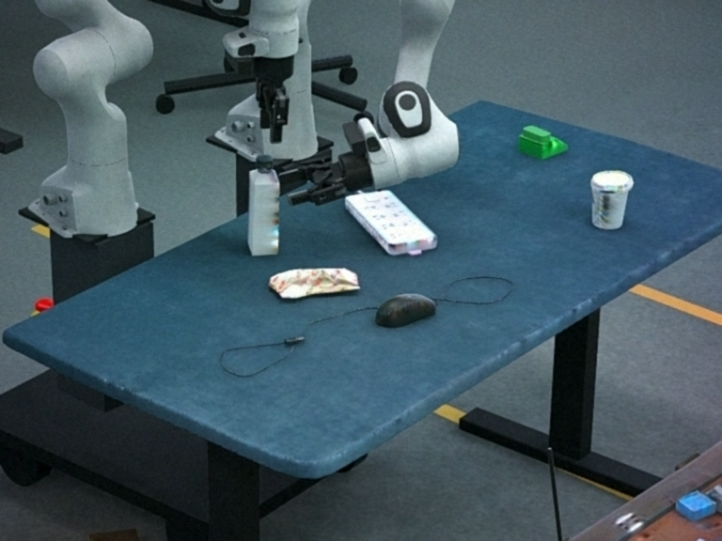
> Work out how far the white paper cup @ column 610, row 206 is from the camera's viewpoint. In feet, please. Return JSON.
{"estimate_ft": 14.3}
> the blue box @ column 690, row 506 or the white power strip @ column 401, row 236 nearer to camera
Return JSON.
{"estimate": "blue box"}
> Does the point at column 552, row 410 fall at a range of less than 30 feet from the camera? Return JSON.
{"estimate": true}
